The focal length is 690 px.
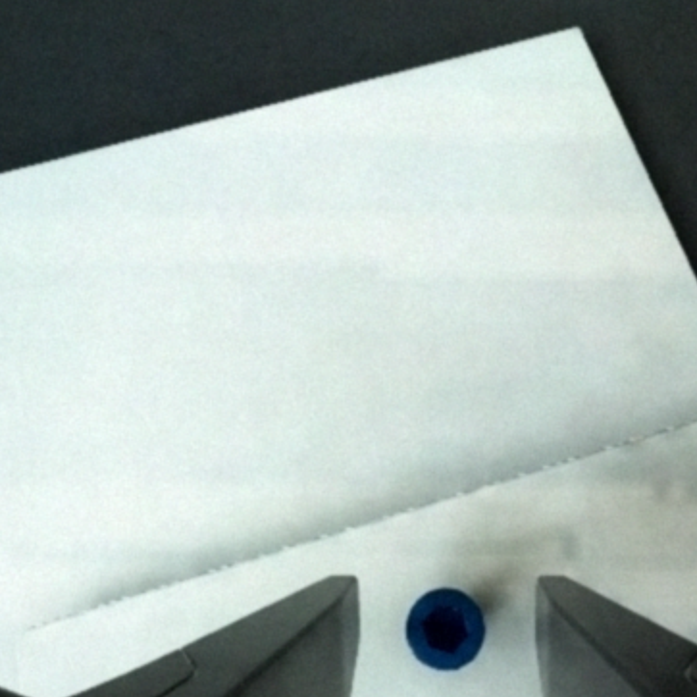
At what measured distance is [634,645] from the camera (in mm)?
62

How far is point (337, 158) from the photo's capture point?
0.177 metres

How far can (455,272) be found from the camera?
0.160 metres

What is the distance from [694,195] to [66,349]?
0.505 ft

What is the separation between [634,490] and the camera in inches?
4.76

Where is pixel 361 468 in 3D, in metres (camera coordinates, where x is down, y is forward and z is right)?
(0.026, 0.145, 0.004)

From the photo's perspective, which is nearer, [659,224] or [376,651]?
[376,651]

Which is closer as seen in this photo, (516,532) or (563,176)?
(516,532)

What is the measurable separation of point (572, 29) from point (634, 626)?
6.44 inches

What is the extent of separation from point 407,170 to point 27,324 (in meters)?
0.095

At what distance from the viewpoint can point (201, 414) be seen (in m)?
0.156

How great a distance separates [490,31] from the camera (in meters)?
0.194

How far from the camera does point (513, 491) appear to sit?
12.5 cm

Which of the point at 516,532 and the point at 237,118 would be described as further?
the point at 237,118

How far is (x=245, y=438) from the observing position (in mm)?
152

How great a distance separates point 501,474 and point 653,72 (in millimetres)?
120

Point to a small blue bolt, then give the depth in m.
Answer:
[457,619], 0.108 m

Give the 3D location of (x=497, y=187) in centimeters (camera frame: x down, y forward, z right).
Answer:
(-3.8, 16.7, 3.8)
